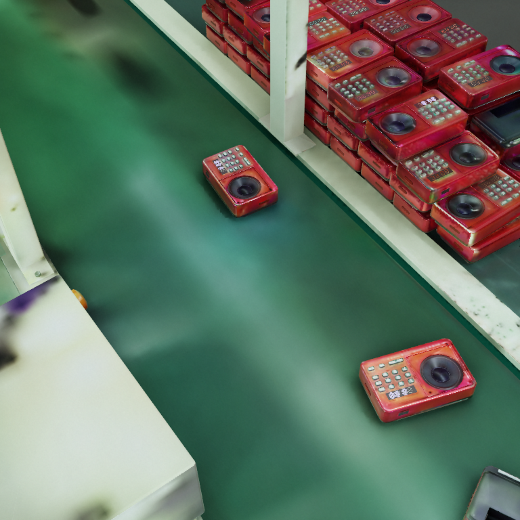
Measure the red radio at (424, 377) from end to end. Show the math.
Actual size ≈ 11.7 cm
Endpoints: (367, 394), (466, 365)
Size in the image = √((466 - 367)² + (394 - 365)²) = 103 px
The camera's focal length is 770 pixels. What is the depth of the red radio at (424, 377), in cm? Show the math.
Distance = focal length × actual size / size in the image = 770 × 11.7 / 103 = 87.5 cm
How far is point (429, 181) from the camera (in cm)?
97.3
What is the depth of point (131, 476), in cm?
68.9
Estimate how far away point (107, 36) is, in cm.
143.4
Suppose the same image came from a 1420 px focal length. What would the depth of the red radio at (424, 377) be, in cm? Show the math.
Distance = focal length × actual size / size in the image = 1420 × 11.7 / 103 = 161.3 cm
